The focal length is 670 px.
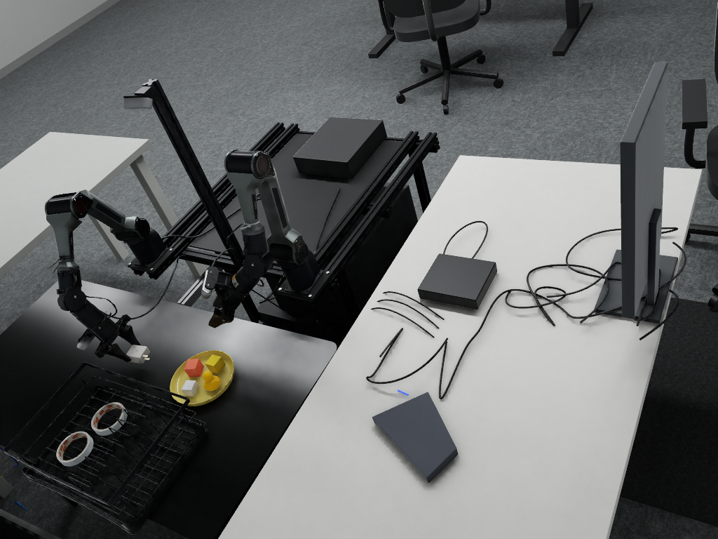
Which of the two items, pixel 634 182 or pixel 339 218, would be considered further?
pixel 339 218

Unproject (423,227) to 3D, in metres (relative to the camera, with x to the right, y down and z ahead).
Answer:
(0.185, -0.120, 1.917)

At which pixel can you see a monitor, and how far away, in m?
[641, 229], 1.280 m

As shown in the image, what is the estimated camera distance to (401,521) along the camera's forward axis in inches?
50.33

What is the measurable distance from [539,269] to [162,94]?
103.5 cm

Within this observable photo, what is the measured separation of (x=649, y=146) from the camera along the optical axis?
3.983ft

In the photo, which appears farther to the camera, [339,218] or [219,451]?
[339,218]

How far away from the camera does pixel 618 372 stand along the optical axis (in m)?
1.395

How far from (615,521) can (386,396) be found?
35.78 inches

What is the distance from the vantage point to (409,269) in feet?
5.914

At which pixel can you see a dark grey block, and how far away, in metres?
[429,449], 1.353 metres

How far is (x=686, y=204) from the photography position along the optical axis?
5.598 feet

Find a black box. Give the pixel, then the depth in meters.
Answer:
[458,290], 1.644 meters

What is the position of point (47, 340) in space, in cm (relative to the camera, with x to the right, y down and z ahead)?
(-100.2, 22.9, 214.2)

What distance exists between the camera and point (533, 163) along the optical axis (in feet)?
6.571

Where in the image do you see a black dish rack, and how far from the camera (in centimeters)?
(143, 445), 169.5 centimeters

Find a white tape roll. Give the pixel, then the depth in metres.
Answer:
[114, 426], 1.710 metres

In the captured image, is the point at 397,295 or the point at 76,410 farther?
the point at 76,410

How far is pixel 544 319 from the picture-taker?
155.1 centimetres

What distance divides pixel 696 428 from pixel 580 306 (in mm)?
840

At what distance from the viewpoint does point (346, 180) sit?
2.246 m

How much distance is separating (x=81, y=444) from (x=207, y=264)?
66.8 centimetres
